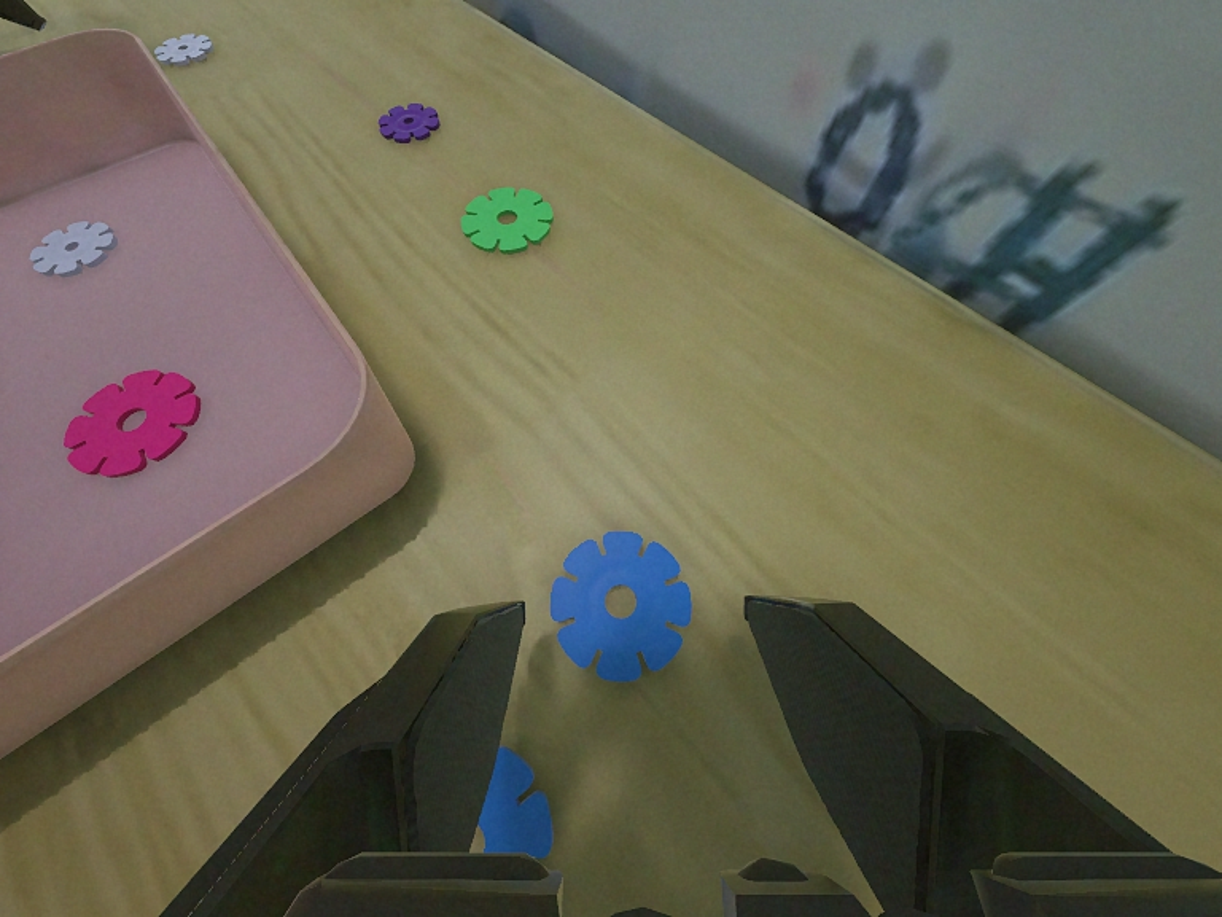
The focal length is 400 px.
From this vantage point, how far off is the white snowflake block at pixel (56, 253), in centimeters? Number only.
17.1
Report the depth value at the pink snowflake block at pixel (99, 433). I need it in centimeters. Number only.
13.7
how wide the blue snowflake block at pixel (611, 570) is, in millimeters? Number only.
39
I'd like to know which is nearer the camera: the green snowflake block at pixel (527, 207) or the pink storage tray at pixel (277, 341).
pink storage tray
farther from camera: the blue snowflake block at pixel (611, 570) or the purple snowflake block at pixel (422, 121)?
purple snowflake block
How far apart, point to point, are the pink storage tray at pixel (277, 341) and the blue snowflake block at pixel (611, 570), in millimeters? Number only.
157
